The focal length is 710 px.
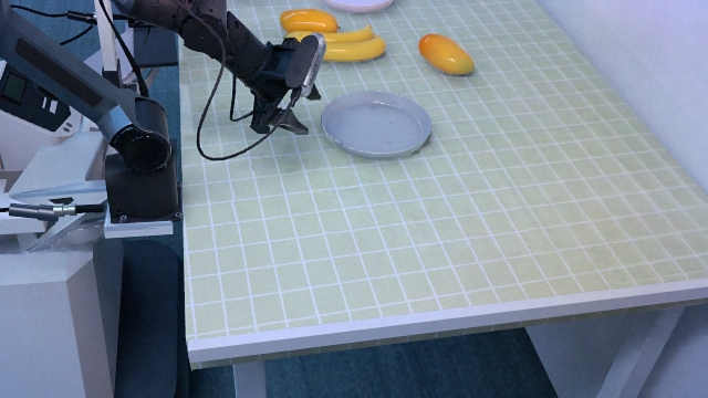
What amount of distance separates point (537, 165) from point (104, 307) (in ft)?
2.736

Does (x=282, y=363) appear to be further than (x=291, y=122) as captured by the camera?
Yes

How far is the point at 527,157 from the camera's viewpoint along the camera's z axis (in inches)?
45.88

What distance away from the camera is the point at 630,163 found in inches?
45.99

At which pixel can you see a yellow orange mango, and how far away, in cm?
[304, 19], 139.3 cm

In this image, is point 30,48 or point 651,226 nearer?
point 30,48

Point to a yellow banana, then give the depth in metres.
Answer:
(362,48), 1.347 metres

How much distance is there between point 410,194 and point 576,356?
0.749 m

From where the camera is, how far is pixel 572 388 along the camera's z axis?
1.625 metres

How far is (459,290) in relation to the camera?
93.4cm

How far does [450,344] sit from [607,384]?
0.568 m

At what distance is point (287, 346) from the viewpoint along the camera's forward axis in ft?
2.860

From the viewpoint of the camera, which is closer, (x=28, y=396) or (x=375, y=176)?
(x=375, y=176)

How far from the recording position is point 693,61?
1121mm

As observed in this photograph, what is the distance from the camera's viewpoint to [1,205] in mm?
1120

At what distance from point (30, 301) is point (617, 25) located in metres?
1.150

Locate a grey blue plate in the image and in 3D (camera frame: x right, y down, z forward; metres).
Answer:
(370, 132), at (0.027, -0.112, 1.192)

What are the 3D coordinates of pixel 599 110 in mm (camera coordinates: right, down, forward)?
(443, -161, 1286)

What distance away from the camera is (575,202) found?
1.084 meters

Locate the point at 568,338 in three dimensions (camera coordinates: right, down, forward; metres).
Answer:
(0.489, 0.320, 1.625)
